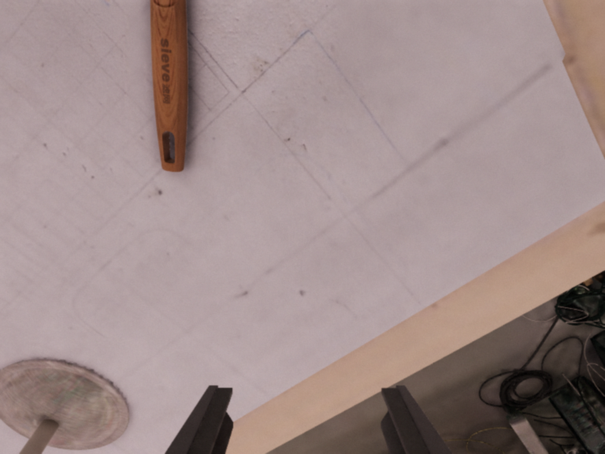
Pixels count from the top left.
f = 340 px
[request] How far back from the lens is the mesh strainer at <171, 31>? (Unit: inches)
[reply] 8.3 inches
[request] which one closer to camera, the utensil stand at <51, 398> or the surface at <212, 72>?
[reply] the surface at <212, 72>
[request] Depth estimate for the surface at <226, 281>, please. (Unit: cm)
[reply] 31.3 centimeters
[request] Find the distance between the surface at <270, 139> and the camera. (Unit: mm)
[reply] 258 millimeters
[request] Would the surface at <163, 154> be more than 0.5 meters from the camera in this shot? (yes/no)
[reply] no
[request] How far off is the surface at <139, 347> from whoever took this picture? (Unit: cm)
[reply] 34.6 centimeters
